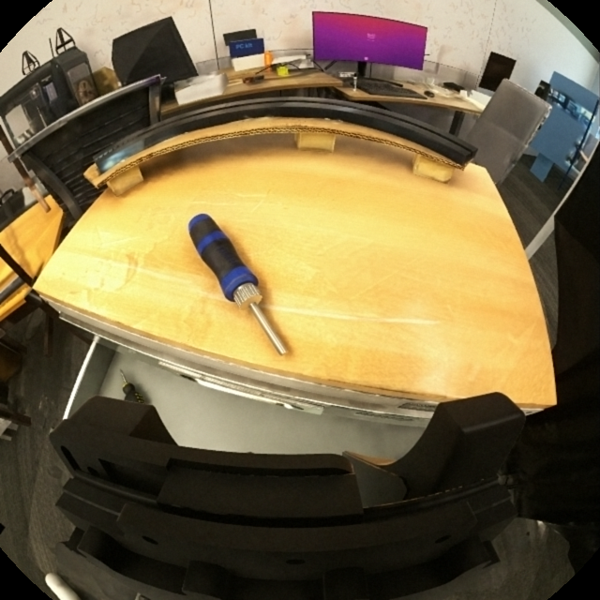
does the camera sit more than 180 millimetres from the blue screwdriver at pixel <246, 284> Yes.
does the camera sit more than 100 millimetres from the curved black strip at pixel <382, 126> Yes.
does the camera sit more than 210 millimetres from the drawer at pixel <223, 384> Yes.
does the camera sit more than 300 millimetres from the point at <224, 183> Yes.
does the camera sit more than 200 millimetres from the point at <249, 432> Yes.
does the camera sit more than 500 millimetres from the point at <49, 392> Yes.
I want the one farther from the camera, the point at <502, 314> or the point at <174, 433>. The point at <174, 433>.
